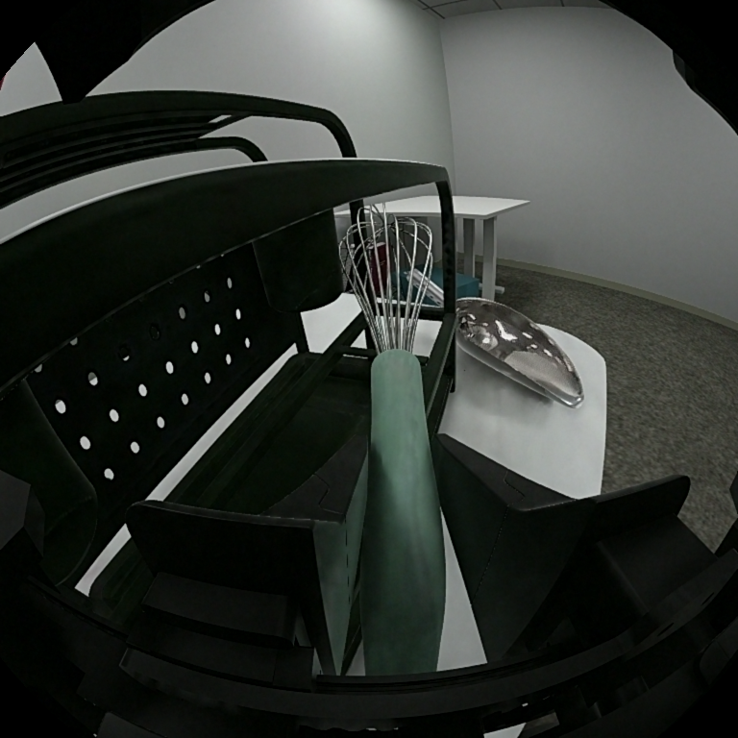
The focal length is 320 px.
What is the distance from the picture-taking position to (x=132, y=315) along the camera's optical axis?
0.162 meters

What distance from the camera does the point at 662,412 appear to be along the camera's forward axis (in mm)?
1077

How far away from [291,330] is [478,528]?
0.300 metres

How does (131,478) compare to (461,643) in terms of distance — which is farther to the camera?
(131,478)

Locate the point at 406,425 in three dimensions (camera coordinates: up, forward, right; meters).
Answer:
(-0.018, 0.103, 0.012)

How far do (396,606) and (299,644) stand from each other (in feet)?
0.131

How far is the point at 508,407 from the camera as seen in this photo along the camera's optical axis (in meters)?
0.288

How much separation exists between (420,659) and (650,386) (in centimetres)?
187.7

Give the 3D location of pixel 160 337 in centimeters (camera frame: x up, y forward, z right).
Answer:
(2.1, 18.6, -14.1)

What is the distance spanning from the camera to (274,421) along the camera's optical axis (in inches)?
7.16

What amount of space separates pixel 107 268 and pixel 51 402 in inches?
7.03

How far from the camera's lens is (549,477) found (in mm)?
215

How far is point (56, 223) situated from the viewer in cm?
1.5

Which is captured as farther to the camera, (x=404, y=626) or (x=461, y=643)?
(x=461, y=643)

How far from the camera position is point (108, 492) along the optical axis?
0.149 metres

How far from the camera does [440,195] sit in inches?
8.30

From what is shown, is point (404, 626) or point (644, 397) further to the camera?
point (644, 397)
